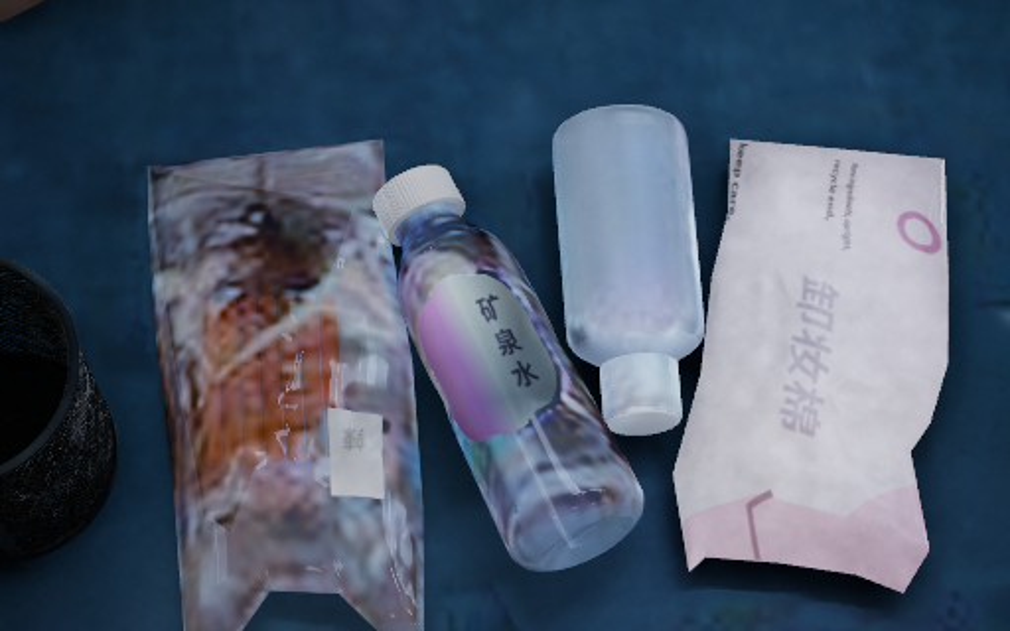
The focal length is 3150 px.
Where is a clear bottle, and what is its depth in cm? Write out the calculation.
Position in the image: (537, 409)
Edge pixels: (419, 209), (593, 557)
Size in the image = √((593 − 419)² + (557 − 209)²) = 389 px
Physical size ≈ 14.7 cm
Distance = focal length × physical size ÷ size in the image = 3150 × 14.7 ÷ 389 = 119.0 cm
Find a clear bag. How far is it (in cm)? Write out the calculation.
Position in the image: (290, 288)
Edge pixels: (163, 407), (413, 383)
Size in the image = √((413 − 163)² + (407 − 383)²) = 251 px
Physical size ≈ 9.6 cm
Distance = focal length × physical size ÷ size in the image = 3150 × 9.6 ÷ 251 = 120.5 cm
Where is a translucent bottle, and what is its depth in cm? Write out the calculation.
Position in the image: (655, 269)
Edge pixels: (618, 104), (637, 352)
Size in the image = √((637 − 618)² + (352 − 104)²) = 249 px
Physical size ≈ 9.8 cm
Distance = focal length × physical size ÷ size in the image = 3150 × 9.8 ÷ 249 = 124.0 cm
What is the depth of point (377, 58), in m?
1.26
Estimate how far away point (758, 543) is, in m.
1.16
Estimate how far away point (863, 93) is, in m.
1.24
